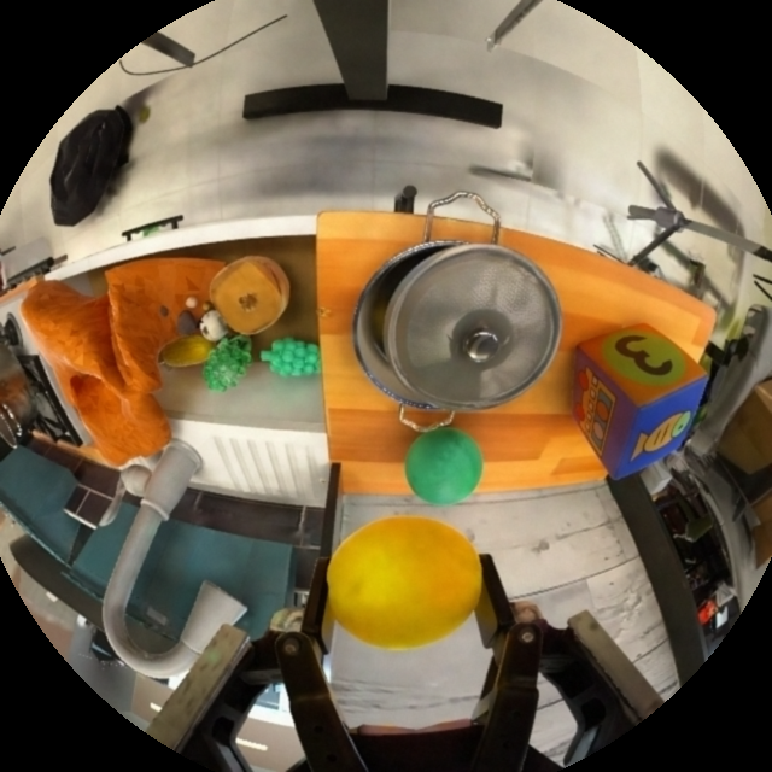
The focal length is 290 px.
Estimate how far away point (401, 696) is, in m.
0.12
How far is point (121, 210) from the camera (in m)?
0.51
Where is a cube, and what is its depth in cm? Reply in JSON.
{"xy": [616, 381], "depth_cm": 14.0}
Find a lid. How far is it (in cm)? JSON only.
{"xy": [477, 293], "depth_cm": 13.1}
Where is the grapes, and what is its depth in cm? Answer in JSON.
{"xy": [298, 356], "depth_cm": 27.3}
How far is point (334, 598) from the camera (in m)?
0.08
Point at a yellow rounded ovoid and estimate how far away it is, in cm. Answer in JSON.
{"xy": [430, 595], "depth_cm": 7.5}
